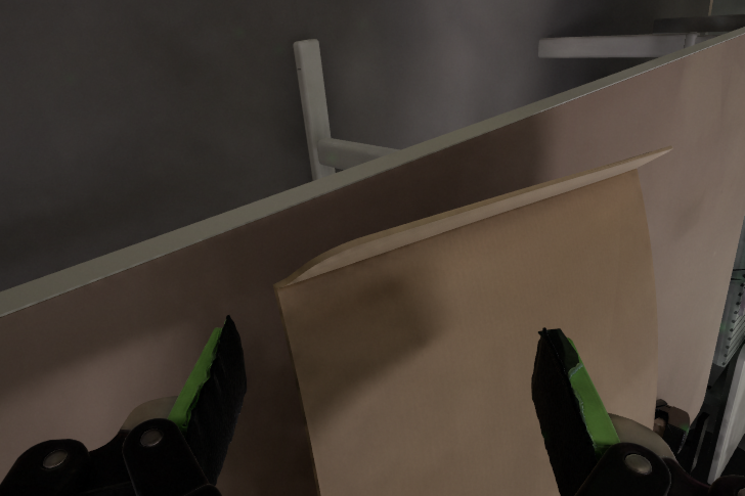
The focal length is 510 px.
How far in front of the end effector tip, along its axis, is the point at <260, 342>?

about 3.1 cm

How far in front of the end effector tip, along its axis, is the point at <646, 373>?

about 10.4 cm

How far in front of the end effector tip, along its axis, is the point at <445, 165>?

about 11.8 cm

Is the point at <445, 165> right of the gripper or left of it?

right

